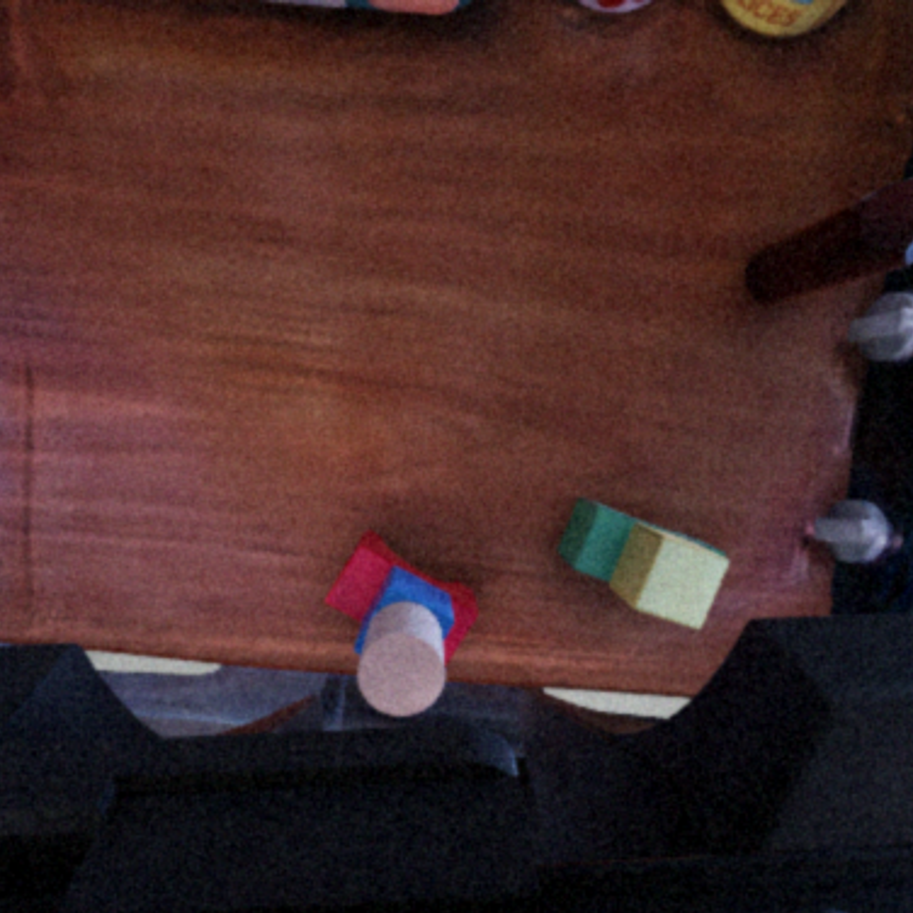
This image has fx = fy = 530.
How long is the cream cylinder at column 392, row 632 physically in mm?
38
How far should the jaws open to grab the cream cylinder at column 392, row 632 in mm?
27
Say the depth of the blue cube at column 416, row 593. Use mm.
207
Depth estimate for the red arch at column 350, row 588, please. Use mm.
229
Along the viewing direction, how far away is the stove knob at column 909, row 319 in mm?
222
